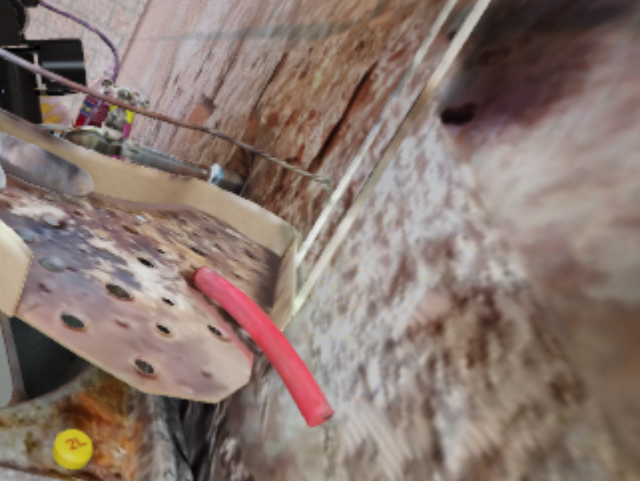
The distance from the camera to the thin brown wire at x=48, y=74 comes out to 0.228 m.
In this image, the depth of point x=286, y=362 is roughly 0.200 m.
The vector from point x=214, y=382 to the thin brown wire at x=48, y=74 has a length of 0.187 m.
